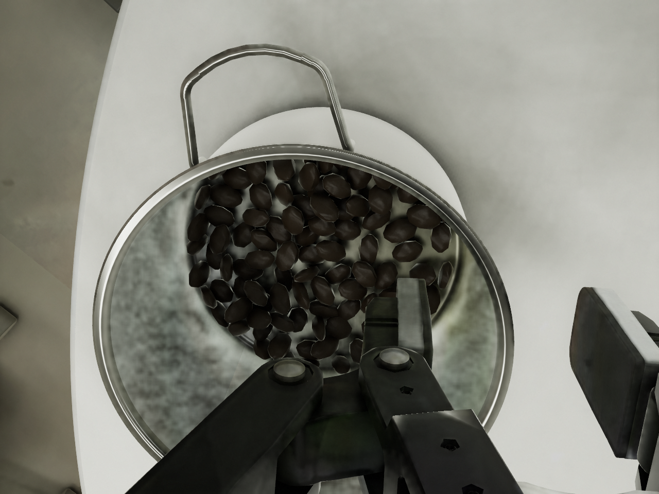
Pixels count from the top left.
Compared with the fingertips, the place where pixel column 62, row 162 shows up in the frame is higher.
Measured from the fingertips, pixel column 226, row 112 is 100 mm away.
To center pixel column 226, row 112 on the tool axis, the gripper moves 75 mm to the left and 40 mm up.
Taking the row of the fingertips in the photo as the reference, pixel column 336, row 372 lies below it.
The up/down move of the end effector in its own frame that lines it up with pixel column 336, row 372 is 43 mm down.
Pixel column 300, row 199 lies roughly 72 mm from the fingertips.
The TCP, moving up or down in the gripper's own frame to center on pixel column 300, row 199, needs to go 15 mm up.
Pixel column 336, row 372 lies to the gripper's left.
